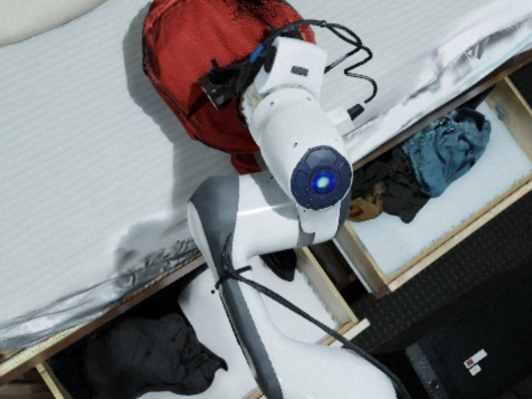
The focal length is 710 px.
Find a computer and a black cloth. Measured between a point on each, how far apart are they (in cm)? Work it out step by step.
Computer: at (446, 367), depth ≈ 185.7 cm
Black cloth: at (140, 341), depth ≈ 153.3 cm
Offset across the image ≈ 71.0 cm
Depth offset = 185.7 - 153.3 = 32.4 cm
Total distance = √(offset across the image² + depth offset²) = √(71.0² + 32.4²) = 78.0 cm
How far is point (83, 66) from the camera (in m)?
1.119
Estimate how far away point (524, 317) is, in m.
1.942
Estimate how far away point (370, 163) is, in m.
1.785
